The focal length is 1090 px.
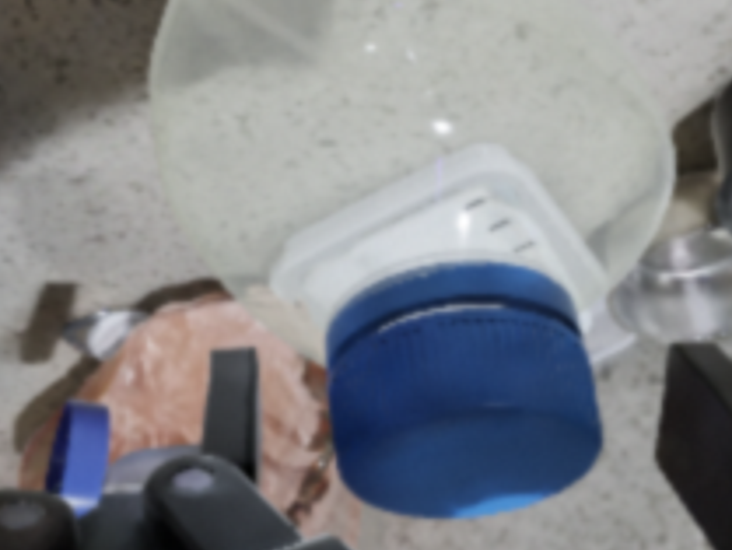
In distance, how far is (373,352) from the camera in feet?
0.526

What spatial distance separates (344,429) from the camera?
16.1 cm

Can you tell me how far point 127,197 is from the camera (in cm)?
55.0

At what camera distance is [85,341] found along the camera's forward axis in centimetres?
66.1

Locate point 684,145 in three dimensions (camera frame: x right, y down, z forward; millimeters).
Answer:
(156, -64, 549)

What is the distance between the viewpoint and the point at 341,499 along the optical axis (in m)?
0.586

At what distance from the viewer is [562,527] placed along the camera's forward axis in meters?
0.662

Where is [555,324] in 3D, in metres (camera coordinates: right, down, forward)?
(0.027, 0.007, 0.162)

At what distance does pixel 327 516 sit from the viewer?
1.909 feet

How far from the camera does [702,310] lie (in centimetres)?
62.8

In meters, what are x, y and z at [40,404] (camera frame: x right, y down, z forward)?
(-0.220, 0.088, 0.722)

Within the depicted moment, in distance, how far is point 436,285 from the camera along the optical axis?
0.529ft
